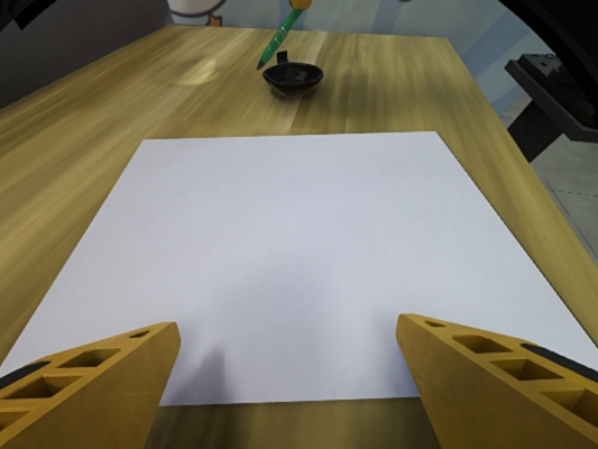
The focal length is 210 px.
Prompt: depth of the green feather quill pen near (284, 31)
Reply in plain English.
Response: It's roughly 195 mm from the lens.

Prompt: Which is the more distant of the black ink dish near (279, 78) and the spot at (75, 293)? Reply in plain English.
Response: That's the black ink dish near (279, 78).

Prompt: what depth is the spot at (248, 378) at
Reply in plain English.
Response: Roughly 102 mm.

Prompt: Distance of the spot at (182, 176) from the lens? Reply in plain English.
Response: Approximately 182 mm.

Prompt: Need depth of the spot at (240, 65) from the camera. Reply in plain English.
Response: It's about 336 mm away.

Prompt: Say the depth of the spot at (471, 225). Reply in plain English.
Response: About 158 mm.

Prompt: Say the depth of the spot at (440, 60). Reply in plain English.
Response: The depth is 353 mm.

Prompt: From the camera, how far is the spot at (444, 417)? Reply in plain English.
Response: Roughly 69 mm.

